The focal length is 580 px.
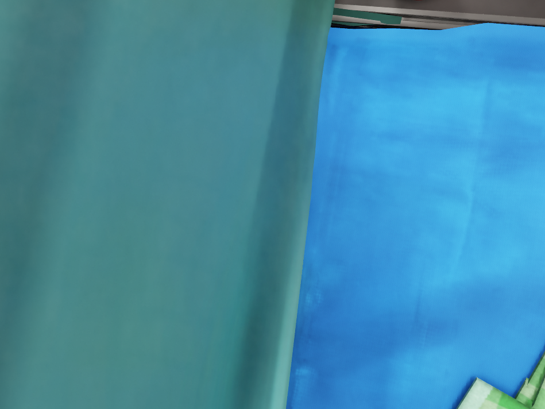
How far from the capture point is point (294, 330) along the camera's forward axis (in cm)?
62.4

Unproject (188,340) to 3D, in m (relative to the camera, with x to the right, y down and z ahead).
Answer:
(-0.068, 0.111, 0.476)

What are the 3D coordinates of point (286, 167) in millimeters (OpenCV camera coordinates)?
(14, -38, 591)

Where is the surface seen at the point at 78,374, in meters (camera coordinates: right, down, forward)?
(-0.110, 0.096, 0.329)

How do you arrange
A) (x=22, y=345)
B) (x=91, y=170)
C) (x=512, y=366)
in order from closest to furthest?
(x=22, y=345), (x=91, y=170), (x=512, y=366)

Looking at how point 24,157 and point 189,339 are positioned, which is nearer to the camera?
point 24,157

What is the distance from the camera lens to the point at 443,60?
0.600 m

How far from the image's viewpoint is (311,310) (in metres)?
0.623

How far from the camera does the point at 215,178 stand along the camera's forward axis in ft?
1.530

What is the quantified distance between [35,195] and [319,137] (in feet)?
1.351

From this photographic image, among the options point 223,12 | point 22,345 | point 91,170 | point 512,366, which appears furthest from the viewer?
point 512,366

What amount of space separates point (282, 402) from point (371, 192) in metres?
0.237

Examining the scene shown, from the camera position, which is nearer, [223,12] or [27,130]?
[27,130]

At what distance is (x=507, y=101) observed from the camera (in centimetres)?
58.9

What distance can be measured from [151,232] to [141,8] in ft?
0.471

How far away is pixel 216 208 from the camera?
1.574ft

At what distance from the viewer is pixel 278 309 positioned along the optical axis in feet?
1.969

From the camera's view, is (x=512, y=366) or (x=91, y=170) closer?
(x=91, y=170)

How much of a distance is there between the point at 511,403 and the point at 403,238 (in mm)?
178

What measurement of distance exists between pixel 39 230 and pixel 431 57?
45.9cm

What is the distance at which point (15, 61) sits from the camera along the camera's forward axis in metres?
0.233

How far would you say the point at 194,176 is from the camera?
42.9cm

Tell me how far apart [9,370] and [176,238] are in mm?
167
